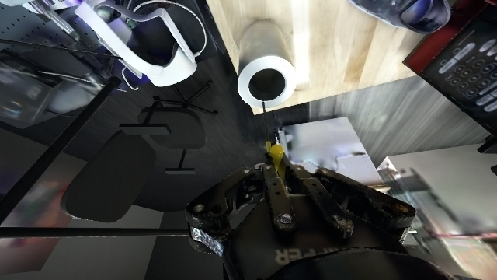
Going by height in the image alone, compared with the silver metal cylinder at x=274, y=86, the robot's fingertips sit lower.
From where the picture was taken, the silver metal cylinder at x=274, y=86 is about 29.5 centimeters away.
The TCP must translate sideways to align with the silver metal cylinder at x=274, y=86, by 2.7 centimeters to the right.
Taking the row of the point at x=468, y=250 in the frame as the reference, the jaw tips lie above it.
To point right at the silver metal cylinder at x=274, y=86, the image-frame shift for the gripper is up.
